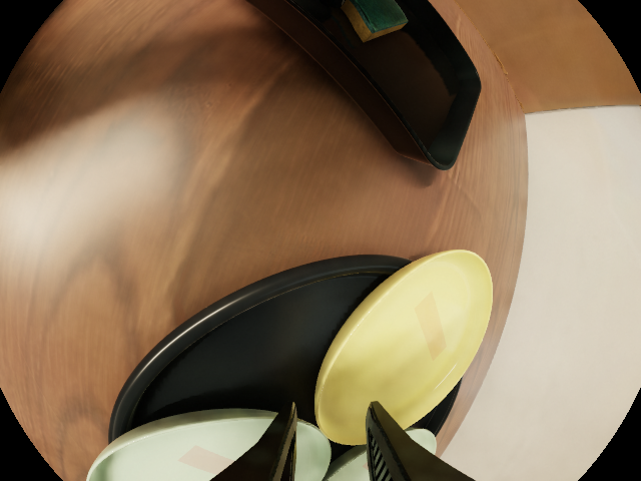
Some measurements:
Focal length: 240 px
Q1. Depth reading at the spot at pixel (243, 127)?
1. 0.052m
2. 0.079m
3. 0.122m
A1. 3. 0.122m

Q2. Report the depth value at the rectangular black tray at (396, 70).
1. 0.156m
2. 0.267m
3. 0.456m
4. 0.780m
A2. 1. 0.156m

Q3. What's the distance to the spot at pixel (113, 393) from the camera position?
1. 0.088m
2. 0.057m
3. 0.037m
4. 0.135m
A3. 1. 0.088m

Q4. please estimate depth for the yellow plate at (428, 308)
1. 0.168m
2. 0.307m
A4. 1. 0.168m

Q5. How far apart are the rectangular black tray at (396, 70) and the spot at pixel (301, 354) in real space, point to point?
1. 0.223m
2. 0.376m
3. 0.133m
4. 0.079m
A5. 1. 0.223m

